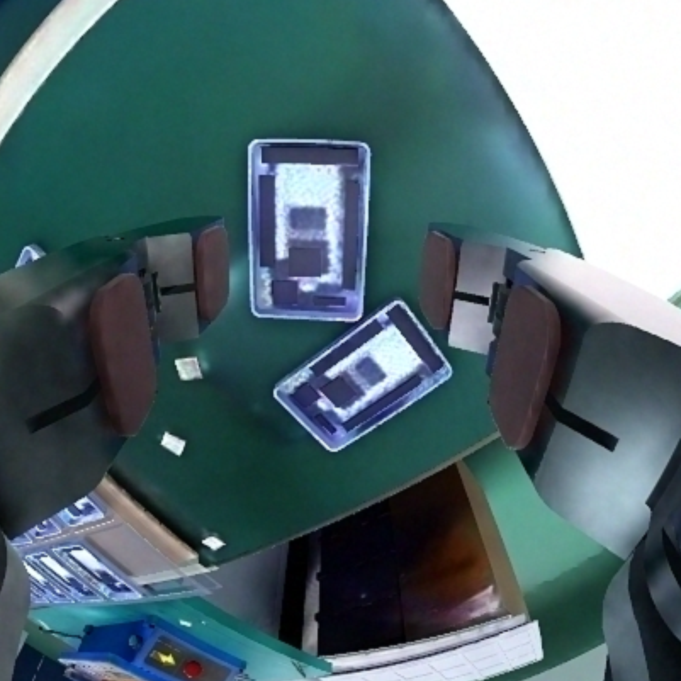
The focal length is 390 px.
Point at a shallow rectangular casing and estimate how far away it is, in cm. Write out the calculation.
Position in the image: (332, 219)
Endpoints: (248, 230), (366, 230)
Size in pixels = 366 - 248 = 118 px
Physical size: about 6.6 cm
Distance from the camera = focal length * physical size / size in pixels = 390 * 6.6 / 118 = 21.8 cm
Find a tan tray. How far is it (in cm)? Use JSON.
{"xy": [129, 549], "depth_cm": 31.9}
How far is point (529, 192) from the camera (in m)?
0.199
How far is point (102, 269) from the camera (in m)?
0.064
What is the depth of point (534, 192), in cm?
19.8
